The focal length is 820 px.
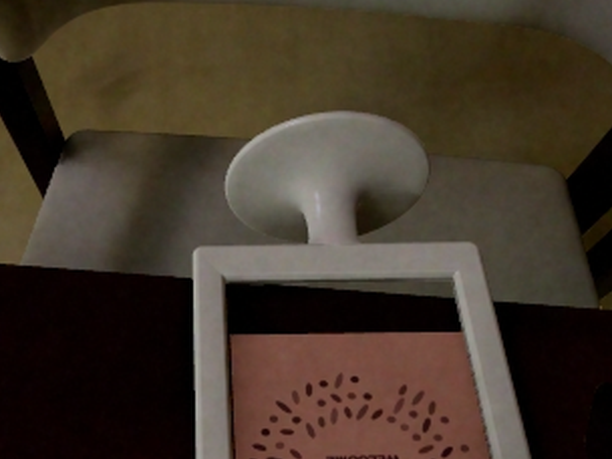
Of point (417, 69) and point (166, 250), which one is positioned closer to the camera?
point (166, 250)

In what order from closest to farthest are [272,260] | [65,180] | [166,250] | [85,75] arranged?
[272,260] → [166,250] → [65,180] → [85,75]

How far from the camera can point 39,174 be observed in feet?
2.819

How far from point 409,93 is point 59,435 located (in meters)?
1.271

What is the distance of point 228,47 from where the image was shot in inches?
59.87

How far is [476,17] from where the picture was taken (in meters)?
0.744

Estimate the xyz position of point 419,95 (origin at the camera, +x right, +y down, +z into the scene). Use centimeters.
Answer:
(19.6, -23.5, 148.7)

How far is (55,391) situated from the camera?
29.6 cm

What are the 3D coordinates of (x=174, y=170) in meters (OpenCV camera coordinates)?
(-0.137, -0.062, 0.836)

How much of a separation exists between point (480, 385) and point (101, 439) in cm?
14.1

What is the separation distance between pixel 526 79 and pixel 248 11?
525 millimetres

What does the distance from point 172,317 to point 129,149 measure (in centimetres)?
56.3

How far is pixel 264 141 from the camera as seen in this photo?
1.089 ft

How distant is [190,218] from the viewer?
792 millimetres

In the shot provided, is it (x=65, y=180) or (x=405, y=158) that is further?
(x=65, y=180)

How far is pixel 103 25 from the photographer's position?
152.9cm

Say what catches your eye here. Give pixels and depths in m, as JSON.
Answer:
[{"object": "white sign holder", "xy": [335, 397], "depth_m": 0.303}]

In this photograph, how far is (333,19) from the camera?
158.7 centimetres
